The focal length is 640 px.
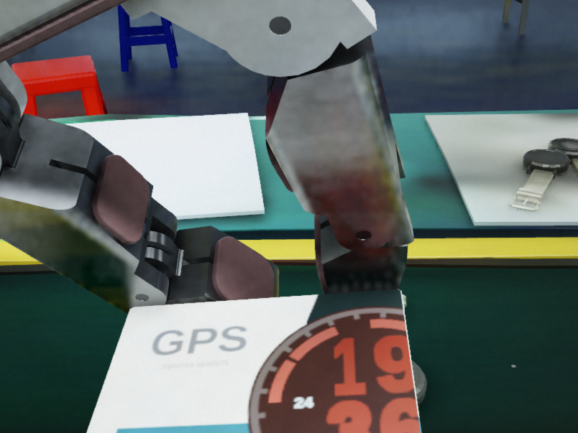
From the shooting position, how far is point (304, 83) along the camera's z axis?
6.10 inches

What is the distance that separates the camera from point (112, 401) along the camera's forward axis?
20.2cm

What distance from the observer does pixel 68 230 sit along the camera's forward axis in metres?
0.201

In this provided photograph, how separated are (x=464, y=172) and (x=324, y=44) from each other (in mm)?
557

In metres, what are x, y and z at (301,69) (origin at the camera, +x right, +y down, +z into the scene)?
(0.003, -0.035, 0.152)

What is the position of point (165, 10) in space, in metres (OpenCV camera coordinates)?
(-0.027, -0.045, 0.139)

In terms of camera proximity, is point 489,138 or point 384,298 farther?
point 489,138

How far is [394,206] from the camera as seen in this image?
191 mm

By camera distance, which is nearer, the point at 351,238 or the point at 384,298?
the point at 351,238

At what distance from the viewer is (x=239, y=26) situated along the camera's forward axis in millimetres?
143

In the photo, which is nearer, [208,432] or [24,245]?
[208,432]

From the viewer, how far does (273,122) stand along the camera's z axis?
0.165 metres

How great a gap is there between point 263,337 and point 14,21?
12.4 centimetres

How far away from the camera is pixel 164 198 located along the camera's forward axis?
0.641 metres

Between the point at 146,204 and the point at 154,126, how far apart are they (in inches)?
24.83

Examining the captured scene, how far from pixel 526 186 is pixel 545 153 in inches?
2.81

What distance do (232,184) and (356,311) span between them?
45.7cm

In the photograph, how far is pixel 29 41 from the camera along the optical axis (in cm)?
14.2

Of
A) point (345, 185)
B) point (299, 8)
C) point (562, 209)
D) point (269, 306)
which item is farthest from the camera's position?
point (562, 209)

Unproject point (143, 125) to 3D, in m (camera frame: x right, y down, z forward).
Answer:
(-0.191, -0.120, 0.839)

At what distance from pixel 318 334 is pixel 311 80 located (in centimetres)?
9.4

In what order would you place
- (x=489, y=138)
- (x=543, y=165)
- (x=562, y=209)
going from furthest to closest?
1. (x=489, y=138)
2. (x=543, y=165)
3. (x=562, y=209)

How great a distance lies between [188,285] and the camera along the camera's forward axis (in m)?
0.238
